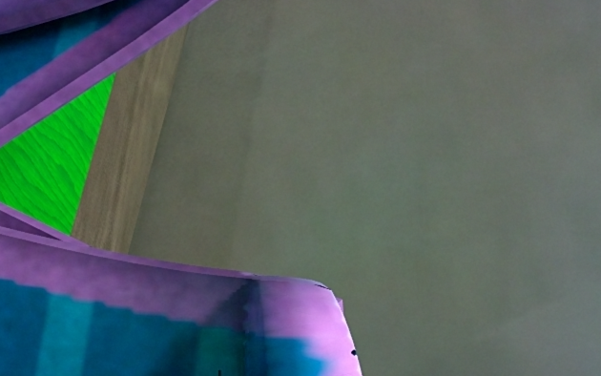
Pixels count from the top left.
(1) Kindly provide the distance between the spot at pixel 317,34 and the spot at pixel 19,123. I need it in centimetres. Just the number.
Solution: 46.7
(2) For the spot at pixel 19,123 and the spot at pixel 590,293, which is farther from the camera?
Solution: spot at pixel 590,293
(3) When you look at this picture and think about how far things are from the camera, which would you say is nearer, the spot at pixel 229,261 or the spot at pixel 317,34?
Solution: spot at pixel 229,261
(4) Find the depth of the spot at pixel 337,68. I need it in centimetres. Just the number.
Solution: 54.5
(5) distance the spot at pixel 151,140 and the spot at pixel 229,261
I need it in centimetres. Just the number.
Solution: 12.3
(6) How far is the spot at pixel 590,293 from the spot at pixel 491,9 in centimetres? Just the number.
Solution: 25.8
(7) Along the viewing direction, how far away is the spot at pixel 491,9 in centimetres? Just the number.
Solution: 55.6
